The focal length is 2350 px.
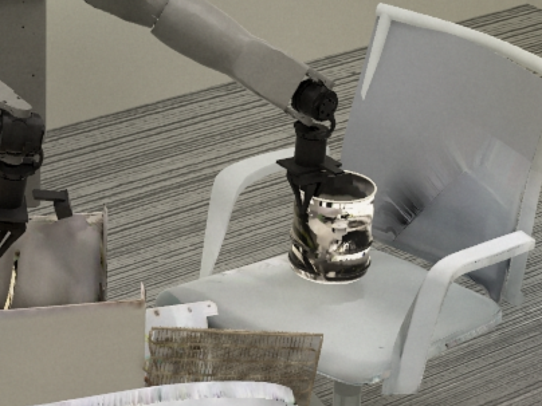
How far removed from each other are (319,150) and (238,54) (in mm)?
234

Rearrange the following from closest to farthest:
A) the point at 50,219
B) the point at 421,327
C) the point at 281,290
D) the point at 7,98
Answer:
the point at 7,98, the point at 50,219, the point at 421,327, the point at 281,290

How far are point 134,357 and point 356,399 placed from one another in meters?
1.040

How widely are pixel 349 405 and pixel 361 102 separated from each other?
1.968 feet

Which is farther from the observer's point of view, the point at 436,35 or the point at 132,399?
the point at 436,35

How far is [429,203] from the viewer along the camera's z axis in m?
4.523

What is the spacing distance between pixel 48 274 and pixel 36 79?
41.6 centimetres

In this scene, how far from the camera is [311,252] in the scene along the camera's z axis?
4.323 metres

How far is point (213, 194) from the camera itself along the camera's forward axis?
4526 mm

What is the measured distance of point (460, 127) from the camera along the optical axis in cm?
445.9

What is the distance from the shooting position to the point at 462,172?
4.449 metres

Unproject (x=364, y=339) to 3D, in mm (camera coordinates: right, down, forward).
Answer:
(167, 245, 4206)

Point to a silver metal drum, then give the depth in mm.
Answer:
(315, 235), 4306 mm

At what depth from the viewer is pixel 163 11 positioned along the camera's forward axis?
4153mm

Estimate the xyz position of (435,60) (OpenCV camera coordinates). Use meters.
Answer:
(0.315, -0.273, 4.515)

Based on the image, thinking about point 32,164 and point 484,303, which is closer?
point 32,164

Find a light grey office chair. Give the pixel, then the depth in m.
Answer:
[435,156], 4.503 m

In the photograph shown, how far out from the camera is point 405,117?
4.552 metres

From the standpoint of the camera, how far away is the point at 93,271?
12.424 feet
